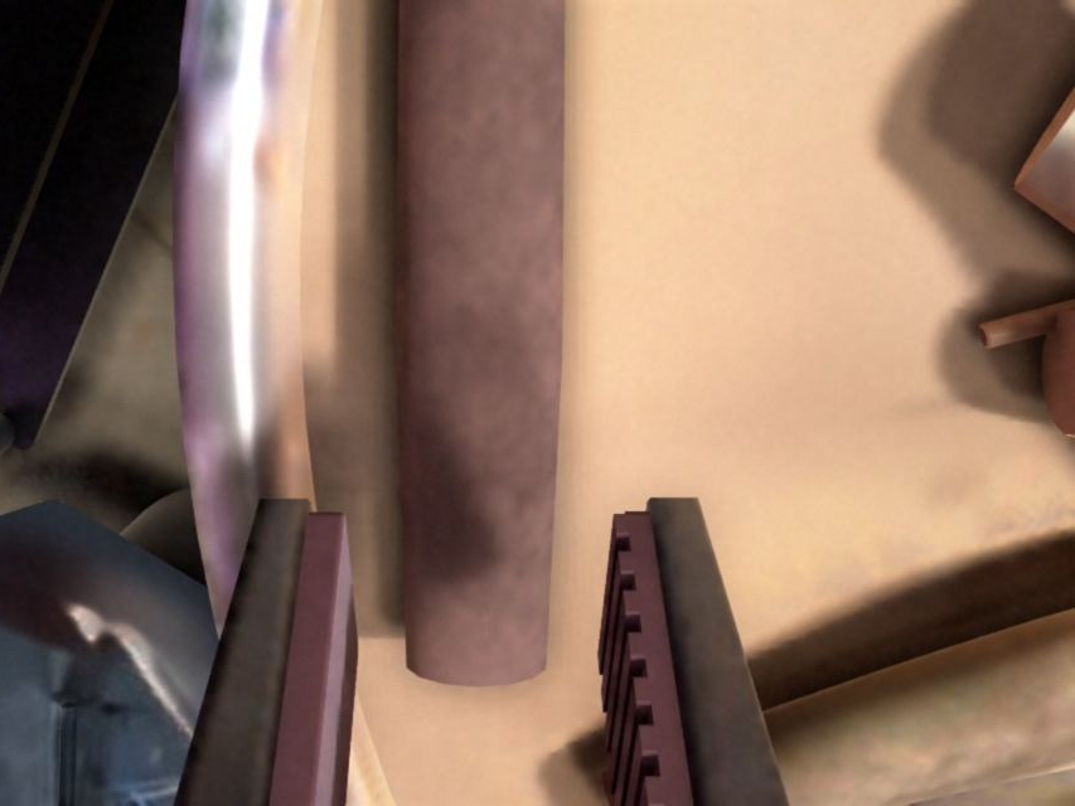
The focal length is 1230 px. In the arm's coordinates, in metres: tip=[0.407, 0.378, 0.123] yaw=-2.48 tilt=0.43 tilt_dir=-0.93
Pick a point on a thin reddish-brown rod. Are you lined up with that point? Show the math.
Thin reddish-brown rod: pixel (1032, 325)
Going straight down, the gripper lands at: (475, 499)
Offset right in the image ~ 0.061 m
Offset up in the image ~ 0.016 m
Image right, in the arm's axes = (cos(yaw), sin(yaw)) = (cos(-2.48), sin(-2.48)) = (-0.789, -0.614)
Image up, in the arm's axes = (-sin(yaw), cos(yaw)) = (0.614, -0.789)
Move = offset right * image right + offset up * image up = 0.061 * (-0.789, -0.614) + 0.016 * (0.614, -0.789) = (-0.038, -0.050) m
Target = tip + move = (0.407, 0.378) + (-0.038, -0.050) = (0.369, 0.328) m
Distance to move = sqrt((-0.038)**2 + (-0.050)**2) = 0.063 m
Lined up (within 0.02 m)? 0.063 >= 0.02, so no
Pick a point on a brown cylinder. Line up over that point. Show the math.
Brown cylinder: pixel (507, 81)
Going straight down, the gripper lands at: (475, 499)
Offset right in the image ~ 0.003 m
Offset up in the image ~ 0.042 m
Image right, in the arm's axes = (cos(yaw), sin(yaw)) = (cos(-2.48), sin(-2.48)) = (-0.789, -0.614)
Image up, in the arm's axes = (-sin(yaw), cos(yaw)) = (0.614, -0.789)
Move = offset right * image right + offset up * image up = 0.003 * (-0.789, -0.614) + 0.042 * (0.614, -0.789) = (0.023, -0.035) m
Target = tip + move = (0.407, 0.378) + (0.023, -0.035) = (0.430, 0.343) m
Distance to move = sqrt(0.023**2 + (-0.035)**2) = 0.042 m
Lined up before moving (within 0.02 m)? 0.042 >= 0.02, so no
